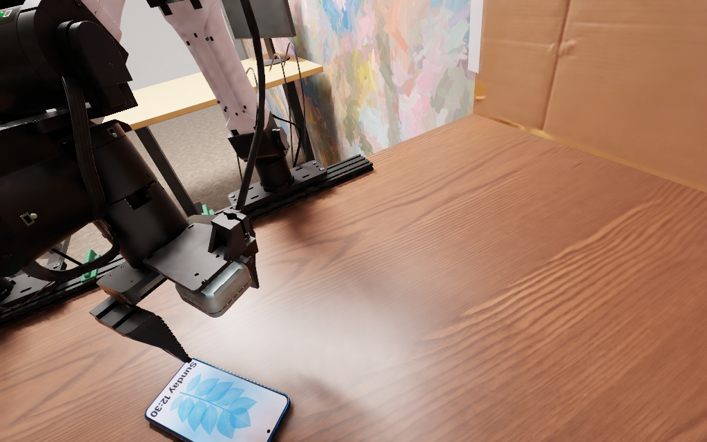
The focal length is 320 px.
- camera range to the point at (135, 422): 36.9 cm
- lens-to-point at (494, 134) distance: 75.5 cm
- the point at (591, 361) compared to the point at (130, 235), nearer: the point at (130, 235)
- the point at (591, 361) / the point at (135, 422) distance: 50.8 cm
